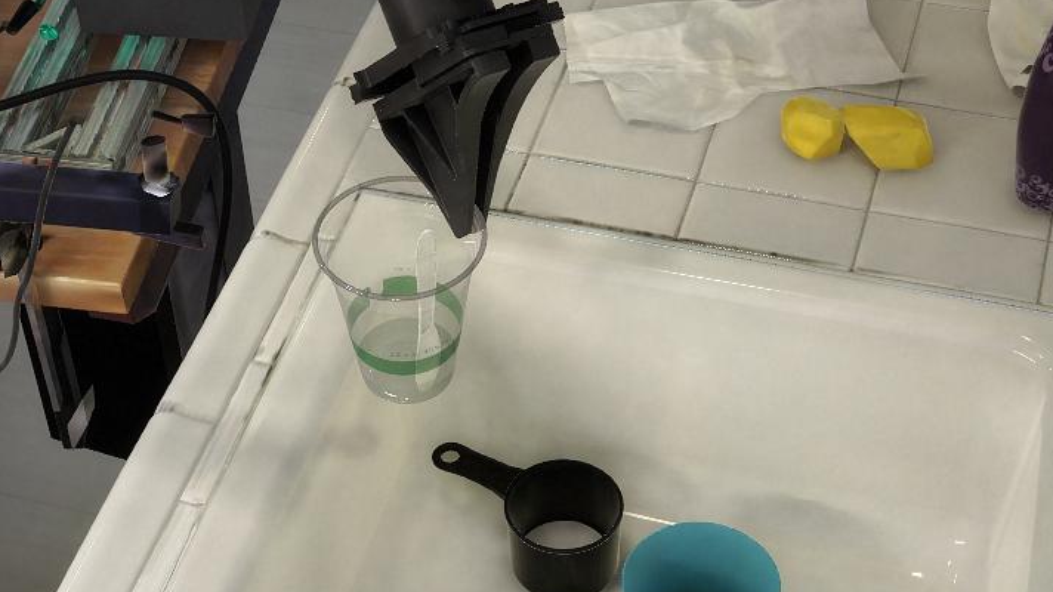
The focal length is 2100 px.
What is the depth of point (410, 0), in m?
1.096
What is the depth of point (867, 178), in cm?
134.2
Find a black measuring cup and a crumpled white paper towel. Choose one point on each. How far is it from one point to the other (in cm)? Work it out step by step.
Black measuring cup: at (549, 566), depth: about 133.7 cm
Crumpled white paper towel: at (703, 73), depth: about 141.8 cm
Offset across the image: about 34.2 cm
Depth offset = 141.8 - 133.7 = 8.1 cm
Distance = sqrt(offset across the image^2 + depth offset^2) = sqrt(34.2^2 + 8.1^2) = 35.1 cm
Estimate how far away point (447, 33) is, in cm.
106.5
